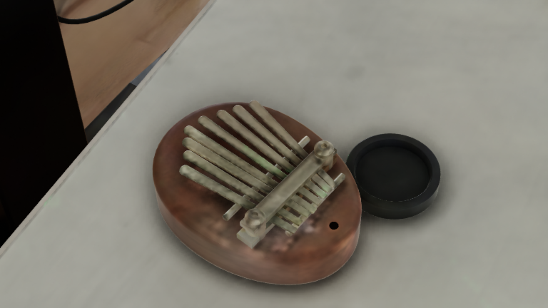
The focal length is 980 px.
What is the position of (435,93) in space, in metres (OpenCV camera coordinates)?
(0.058, -0.022, 0.354)

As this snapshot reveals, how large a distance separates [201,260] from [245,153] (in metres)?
0.037

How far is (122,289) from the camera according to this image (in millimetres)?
305

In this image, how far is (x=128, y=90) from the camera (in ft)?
3.269

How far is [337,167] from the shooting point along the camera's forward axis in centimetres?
31.1

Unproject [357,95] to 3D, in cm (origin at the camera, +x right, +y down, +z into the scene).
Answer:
(3.0, -2.1, 35.4)

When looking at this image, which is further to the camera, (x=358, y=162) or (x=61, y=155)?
(x=61, y=155)

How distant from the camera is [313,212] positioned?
11.62 inches

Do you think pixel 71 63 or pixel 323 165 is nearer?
pixel 323 165

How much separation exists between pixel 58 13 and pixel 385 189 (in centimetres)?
100.8

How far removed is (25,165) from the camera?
0.781 meters

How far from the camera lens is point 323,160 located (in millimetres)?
304

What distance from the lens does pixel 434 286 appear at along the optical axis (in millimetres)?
304

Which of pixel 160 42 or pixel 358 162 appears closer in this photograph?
pixel 358 162

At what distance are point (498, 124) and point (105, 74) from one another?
2.960ft

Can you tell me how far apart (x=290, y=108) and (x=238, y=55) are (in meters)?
0.033

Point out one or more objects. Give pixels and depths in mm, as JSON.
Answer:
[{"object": "brown round kalimba", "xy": [260, 176], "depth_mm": 302}, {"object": "black disk", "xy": [374, 163], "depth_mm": 329}]

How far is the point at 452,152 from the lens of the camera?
33.7 centimetres
